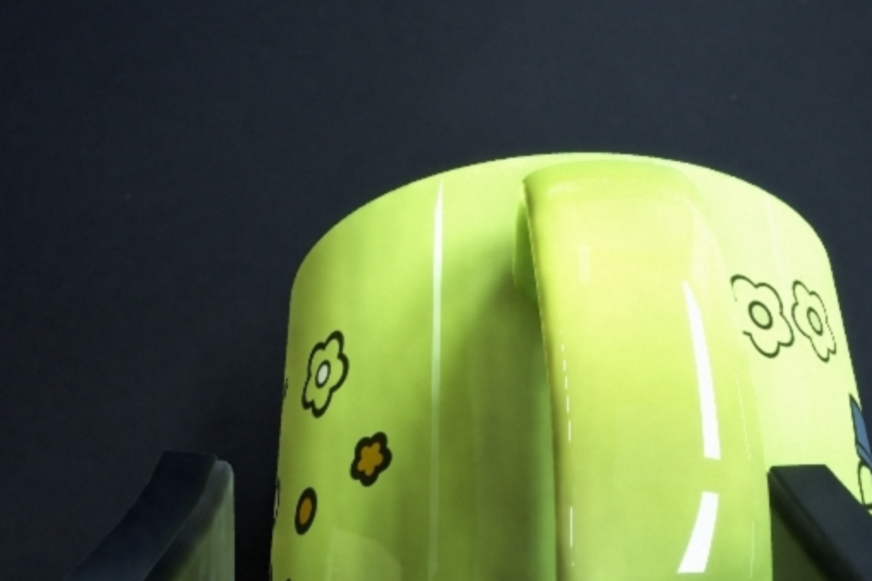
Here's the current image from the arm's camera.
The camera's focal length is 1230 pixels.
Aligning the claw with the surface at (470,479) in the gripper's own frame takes 2 millimetres to the left and 3 millimetres up.
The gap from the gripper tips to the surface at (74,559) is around 118 millimetres.
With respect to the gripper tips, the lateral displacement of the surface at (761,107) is 65 millimetres to the right.
